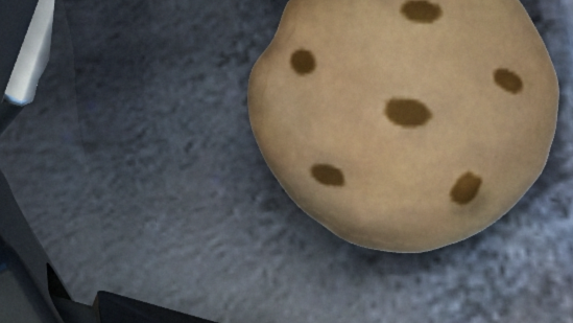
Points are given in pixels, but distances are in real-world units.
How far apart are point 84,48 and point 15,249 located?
0.265 ft

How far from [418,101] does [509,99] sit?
0.016 metres

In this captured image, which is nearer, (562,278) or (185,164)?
(562,278)

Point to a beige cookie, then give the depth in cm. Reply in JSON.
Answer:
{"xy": [426, 51], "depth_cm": 14.2}

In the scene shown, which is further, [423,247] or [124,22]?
[124,22]

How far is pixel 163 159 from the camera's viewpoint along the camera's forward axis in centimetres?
18.9

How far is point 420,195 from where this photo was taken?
0.145 metres

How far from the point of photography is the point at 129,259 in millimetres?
190

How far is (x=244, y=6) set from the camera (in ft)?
0.600

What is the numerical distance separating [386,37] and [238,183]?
0.180ft

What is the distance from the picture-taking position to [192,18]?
7.34 inches

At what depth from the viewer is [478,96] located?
0.143 metres

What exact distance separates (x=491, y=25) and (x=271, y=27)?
2.05 inches

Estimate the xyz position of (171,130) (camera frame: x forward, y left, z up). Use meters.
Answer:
(0.188, 0.024, 0.007)

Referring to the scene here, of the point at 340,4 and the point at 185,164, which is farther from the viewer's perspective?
the point at 185,164

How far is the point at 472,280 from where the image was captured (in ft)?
0.551

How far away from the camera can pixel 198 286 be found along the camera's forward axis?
18.7cm

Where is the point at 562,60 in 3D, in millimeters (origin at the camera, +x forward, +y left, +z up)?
(167, -52, 19)
